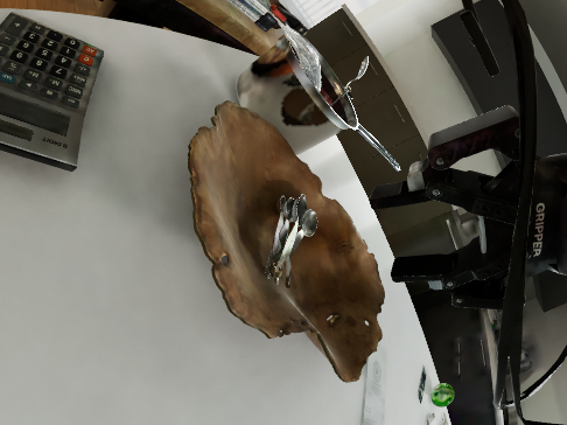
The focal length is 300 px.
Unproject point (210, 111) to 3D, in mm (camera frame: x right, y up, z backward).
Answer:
(-84, 117, -332)

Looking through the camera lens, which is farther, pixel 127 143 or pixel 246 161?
pixel 246 161

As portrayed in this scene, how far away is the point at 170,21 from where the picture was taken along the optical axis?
43.6cm

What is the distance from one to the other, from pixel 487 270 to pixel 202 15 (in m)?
0.54

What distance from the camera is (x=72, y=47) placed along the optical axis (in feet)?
0.60

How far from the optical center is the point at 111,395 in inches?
5.47

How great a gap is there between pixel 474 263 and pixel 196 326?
0.20m

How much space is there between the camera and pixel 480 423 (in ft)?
3.58

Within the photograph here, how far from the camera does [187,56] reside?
0.34 m

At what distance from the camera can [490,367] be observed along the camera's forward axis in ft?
4.40

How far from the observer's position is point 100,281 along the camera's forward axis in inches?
6.52

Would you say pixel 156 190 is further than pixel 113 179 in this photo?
Yes

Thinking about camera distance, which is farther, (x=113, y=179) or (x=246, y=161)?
(x=246, y=161)

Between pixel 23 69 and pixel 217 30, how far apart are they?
1.394ft

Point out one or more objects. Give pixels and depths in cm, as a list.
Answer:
- wooden plate [259, 173]: 32.6 cm
- silver calculator [13, 110]: 12.6 cm

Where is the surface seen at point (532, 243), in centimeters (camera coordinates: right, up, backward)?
(15.4, -1.9, -14.3)

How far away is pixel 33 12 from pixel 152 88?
0.500 ft

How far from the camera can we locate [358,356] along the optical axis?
0.28m
